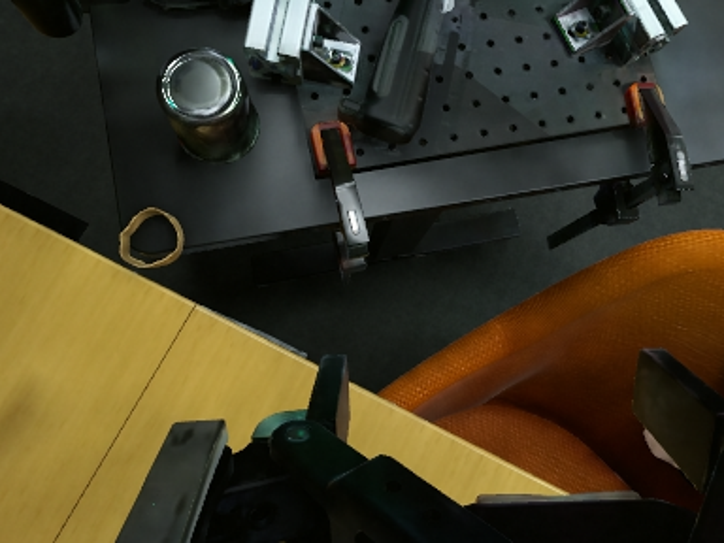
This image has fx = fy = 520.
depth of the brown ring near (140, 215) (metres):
0.376
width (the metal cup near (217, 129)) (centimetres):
5.6
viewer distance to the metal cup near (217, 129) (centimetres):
35.0
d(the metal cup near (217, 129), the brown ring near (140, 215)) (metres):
0.089
